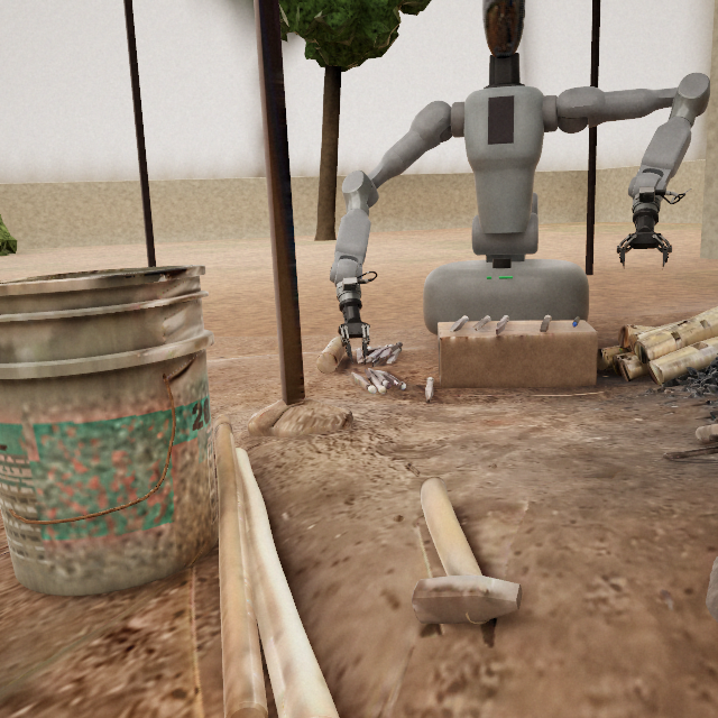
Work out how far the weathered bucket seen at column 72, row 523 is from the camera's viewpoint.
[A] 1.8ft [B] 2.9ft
B
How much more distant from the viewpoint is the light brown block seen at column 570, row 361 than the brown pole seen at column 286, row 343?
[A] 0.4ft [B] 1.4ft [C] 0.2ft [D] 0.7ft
B
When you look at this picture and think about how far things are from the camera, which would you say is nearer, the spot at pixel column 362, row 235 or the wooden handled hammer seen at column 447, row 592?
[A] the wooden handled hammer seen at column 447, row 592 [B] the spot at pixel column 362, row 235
A
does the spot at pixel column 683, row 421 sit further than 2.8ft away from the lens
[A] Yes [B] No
A
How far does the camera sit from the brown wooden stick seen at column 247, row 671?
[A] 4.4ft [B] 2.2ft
B
